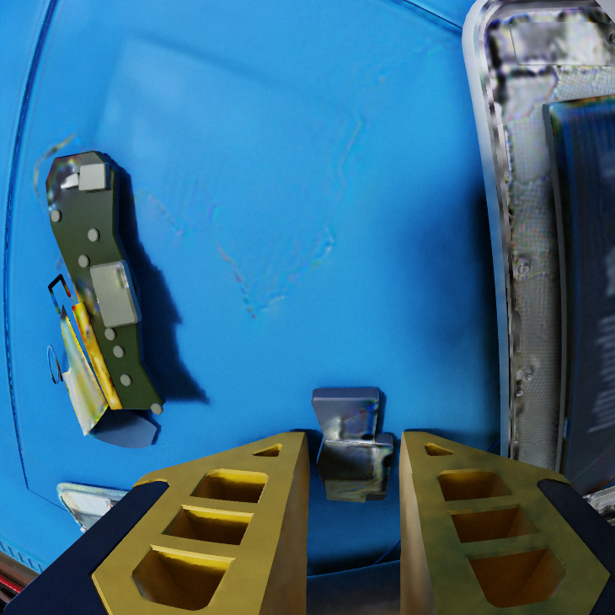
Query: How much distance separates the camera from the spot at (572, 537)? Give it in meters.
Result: About 0.041 m.
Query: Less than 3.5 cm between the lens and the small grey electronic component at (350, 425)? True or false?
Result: False.
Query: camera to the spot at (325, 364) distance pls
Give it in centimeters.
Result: About 8.2 cm.
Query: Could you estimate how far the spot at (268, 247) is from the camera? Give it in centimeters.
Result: About 7.1 cm.
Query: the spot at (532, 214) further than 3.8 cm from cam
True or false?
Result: True.
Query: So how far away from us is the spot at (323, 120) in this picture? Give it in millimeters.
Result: About 61 mm.
